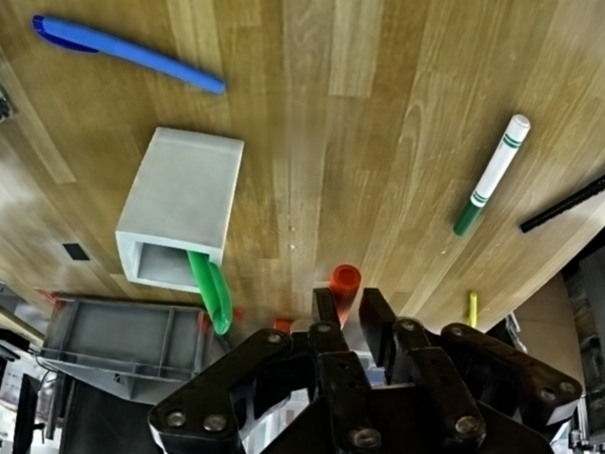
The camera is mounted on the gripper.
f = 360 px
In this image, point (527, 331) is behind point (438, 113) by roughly one hundred thirty-six centimetres.
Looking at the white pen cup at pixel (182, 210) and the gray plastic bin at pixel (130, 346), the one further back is the gray plastic bin.
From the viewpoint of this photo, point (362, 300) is sixteen centimetres away.
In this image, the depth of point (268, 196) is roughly thirty-one centimetres.
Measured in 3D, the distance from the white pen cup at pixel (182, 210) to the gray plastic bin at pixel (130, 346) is thirty-seven centimetres.
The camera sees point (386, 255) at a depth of thirty-eight centimetres.
